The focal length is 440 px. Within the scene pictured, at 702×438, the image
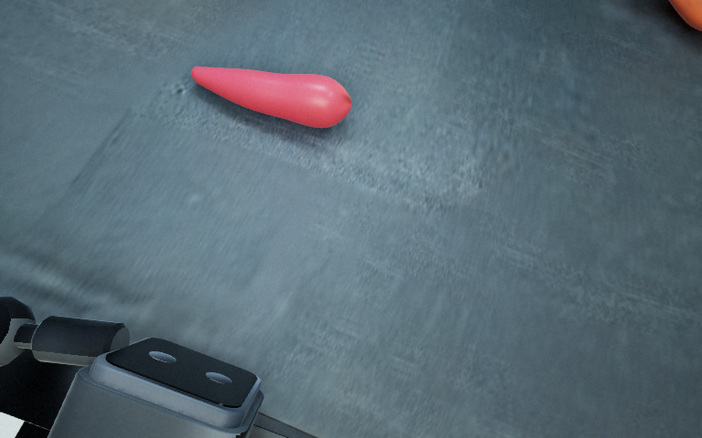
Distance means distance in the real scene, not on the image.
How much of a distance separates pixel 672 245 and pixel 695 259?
12mm

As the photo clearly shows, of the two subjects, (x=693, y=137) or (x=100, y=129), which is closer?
(x=100, y=129)

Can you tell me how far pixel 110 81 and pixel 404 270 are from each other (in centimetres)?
15.4

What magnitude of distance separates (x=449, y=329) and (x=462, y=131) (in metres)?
0.096

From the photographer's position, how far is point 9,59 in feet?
0.623

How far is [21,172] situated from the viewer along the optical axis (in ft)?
0.569

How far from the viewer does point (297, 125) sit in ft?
0.658

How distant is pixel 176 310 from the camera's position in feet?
0.539

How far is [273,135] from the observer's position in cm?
19.7

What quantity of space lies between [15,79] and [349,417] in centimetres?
19.7

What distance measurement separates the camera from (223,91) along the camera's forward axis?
0.189m

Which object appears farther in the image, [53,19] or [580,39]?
[580,39]

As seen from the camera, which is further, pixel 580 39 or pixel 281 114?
pixel 580 39

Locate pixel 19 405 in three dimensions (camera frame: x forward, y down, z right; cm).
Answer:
(14.6, 6.2, -11.0)

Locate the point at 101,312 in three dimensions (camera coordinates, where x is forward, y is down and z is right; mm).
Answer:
(160, 34, -91)

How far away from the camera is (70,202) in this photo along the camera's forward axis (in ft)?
0.566

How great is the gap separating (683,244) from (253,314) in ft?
0.668

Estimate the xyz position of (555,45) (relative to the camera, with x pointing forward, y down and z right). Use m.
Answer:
(0.245, -0.097, 0.114)

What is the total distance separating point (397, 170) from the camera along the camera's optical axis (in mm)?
200

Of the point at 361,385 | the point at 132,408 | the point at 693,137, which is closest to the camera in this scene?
the point at 132,408

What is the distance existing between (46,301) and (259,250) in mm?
78

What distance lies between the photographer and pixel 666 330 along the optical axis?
0.193 metres

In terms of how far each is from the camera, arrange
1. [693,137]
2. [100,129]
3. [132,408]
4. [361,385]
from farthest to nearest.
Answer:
[693,137]
[100,129]
[361,385]
[132,408]
